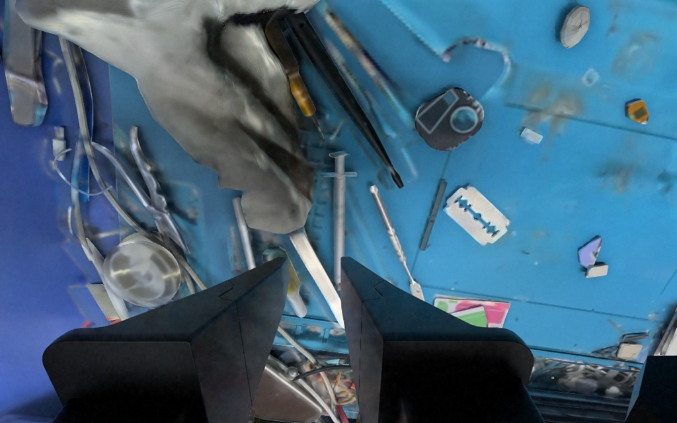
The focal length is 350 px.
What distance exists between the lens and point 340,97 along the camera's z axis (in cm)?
17.4

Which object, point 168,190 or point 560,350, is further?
point 560,350

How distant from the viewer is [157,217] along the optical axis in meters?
0.196

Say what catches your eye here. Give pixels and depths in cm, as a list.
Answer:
- syringe (339, 224): 20.1 cm
- razor blade (476, 199): 20.1 cm
- silvery disc (136, 283): 20.6 cm

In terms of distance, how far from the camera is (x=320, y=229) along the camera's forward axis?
210mm

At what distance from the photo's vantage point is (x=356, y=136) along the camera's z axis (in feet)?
0.619

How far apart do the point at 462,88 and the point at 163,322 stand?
6.76 inches

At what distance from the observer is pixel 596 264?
0.223m

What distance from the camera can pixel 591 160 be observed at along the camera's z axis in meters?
0.196

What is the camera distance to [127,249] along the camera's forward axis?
0.645ft

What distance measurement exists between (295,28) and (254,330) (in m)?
0.136

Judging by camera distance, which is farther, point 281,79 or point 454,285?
point 454,285

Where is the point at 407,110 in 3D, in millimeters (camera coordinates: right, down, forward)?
(37, -54, 184)

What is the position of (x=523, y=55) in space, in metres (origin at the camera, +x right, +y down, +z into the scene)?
(0.093, -0.079, 0.174)

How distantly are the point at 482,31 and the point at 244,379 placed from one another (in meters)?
0.181

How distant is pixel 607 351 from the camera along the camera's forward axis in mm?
250

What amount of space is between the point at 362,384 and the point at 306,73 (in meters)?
0.146

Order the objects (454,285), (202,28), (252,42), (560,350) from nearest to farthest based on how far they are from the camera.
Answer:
(202,28) < (252,42) < (454,285) < (560,350)
